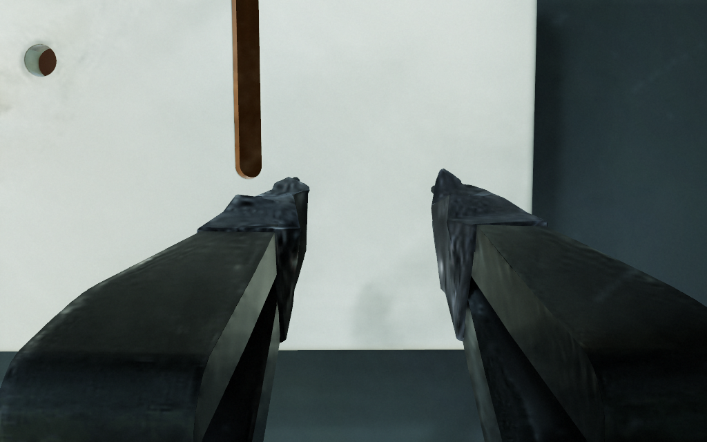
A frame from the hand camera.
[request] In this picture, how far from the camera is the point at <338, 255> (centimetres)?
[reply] 20.5 centimetres
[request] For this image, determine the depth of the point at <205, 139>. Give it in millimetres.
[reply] 200 millimetres
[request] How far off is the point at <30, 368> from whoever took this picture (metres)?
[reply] 0.077 metres
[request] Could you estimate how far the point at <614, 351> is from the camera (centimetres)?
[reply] 8.0 centimetres
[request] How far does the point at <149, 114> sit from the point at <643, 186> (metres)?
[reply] 0.209 metres
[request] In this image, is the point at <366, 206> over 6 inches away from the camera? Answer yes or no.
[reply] yes
